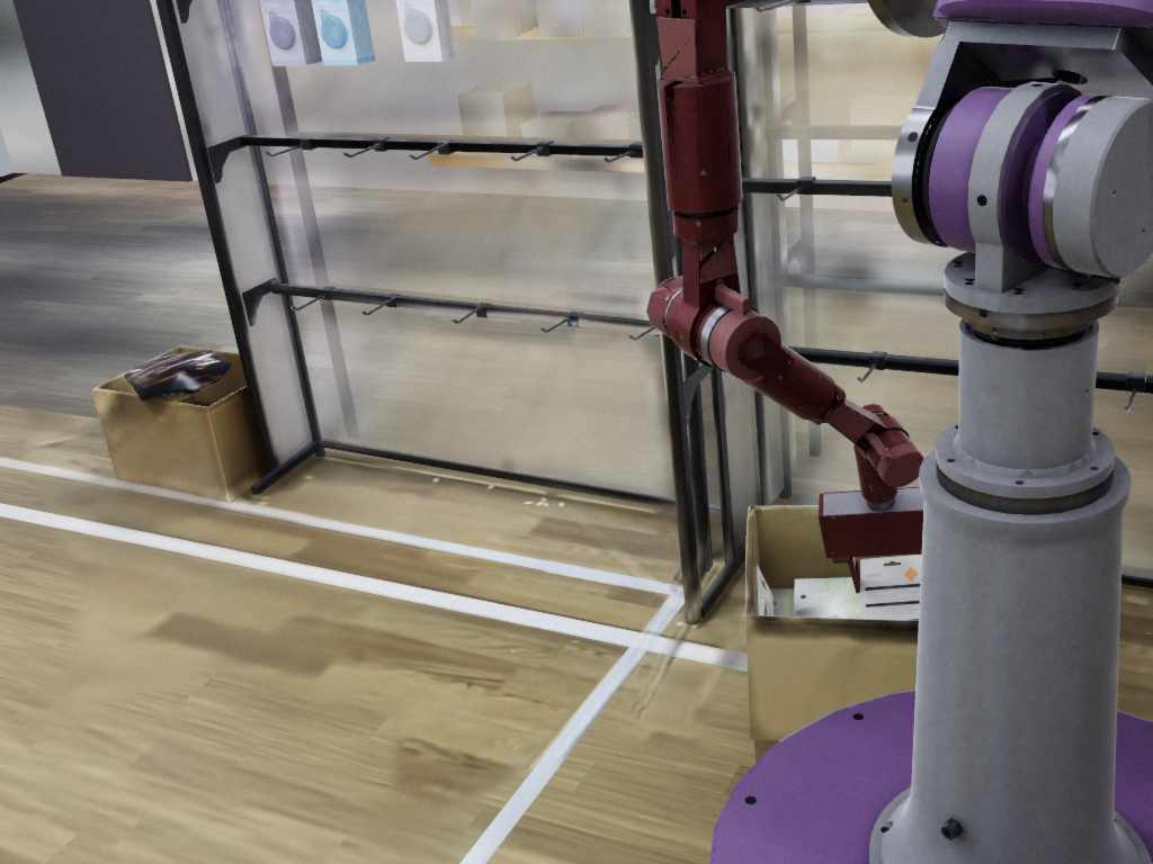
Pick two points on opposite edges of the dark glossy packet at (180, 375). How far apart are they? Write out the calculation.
Physical size ≈ 20.8 cm
Edge pixels: (133, 388), (231, 363)
Apparent size = √((231 − 133)² + (388 − 363)²) = 101 px
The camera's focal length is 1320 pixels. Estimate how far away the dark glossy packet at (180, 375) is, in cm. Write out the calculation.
Depth = focal length × physical size ÷ apparent size = 1320 × 20.8 ÷ 101 = 271.8 cm
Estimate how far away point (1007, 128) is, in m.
0.908
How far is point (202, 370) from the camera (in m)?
2.786
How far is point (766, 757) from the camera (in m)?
1.413
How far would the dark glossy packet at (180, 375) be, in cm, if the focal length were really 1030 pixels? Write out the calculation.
Depth = focal length × physical size ÷ apparent size = 1030 × 20.8 ÷ 101 = 212.1 cm
